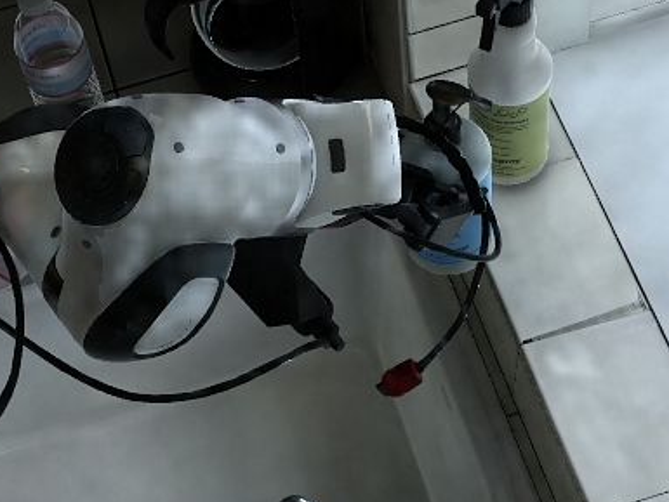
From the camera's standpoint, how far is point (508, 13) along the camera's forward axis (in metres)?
1.233

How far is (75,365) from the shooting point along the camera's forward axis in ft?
5.229

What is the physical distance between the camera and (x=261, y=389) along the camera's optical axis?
169.3 centimetres

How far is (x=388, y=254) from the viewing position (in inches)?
60.03

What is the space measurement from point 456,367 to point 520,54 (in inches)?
11.34

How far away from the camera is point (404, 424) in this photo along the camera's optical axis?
5.414ft

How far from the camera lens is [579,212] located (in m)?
1.379

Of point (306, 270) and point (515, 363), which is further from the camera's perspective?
point (306, 270)

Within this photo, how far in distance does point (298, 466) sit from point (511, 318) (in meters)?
0.397

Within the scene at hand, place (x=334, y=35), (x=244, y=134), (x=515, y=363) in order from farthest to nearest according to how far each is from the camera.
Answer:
(x=334, y=35)
(x=515, y=363)
(x=244, y=134)

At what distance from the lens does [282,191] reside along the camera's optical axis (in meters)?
0.999

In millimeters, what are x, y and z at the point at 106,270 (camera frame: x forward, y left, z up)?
(961, 133, -11)

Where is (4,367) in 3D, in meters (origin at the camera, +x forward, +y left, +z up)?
(1.559, 0.313, -0.110)

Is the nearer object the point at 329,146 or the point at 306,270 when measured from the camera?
the point at 329,146

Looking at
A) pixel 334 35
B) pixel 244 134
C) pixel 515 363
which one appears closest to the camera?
pixel 244 134

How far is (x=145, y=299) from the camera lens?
38.29 inches

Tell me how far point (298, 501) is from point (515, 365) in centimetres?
27.8

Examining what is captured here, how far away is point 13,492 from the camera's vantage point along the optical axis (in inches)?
64.96

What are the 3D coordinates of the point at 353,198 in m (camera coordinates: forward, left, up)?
(1.006, -0.012, 0.032)

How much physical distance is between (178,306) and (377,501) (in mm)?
687

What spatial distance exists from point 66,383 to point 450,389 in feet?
1.355

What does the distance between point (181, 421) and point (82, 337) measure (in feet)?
2.279
